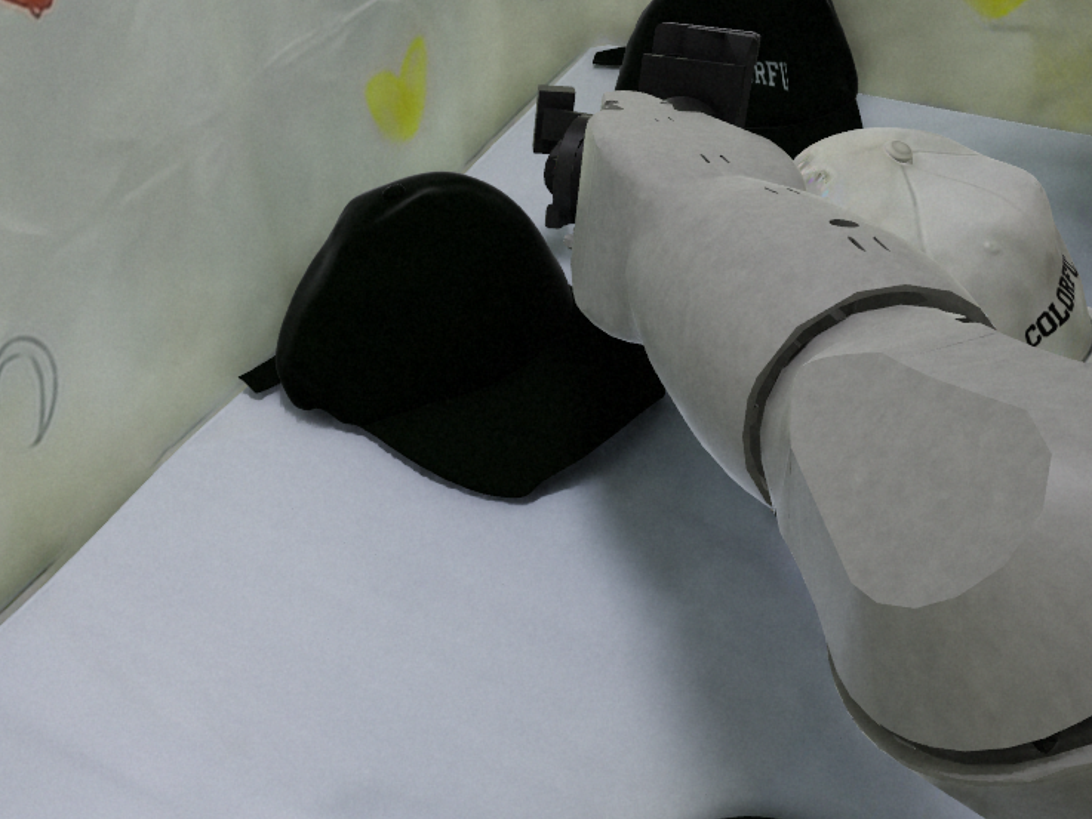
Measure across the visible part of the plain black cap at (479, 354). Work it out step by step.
Actual size ≈ 22.3 cm
Edge pixels: (317, 253), (611, 436)
Apparent size = √((611 − 317)² + (436 − 253)²) = 346 px
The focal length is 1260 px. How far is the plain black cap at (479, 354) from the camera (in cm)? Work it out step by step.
Distance = focal length × actual size / apparent size = 1260 × 22.3 / 346 = 81.2 cm
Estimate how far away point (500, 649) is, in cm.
67.4
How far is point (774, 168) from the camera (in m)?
0.572
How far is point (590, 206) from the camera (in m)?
0.615
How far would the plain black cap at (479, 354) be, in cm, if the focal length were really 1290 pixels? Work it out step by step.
Distance = focal length × actual size / apparent size = 1290 × 22.3 / 346 = 83.1 cm
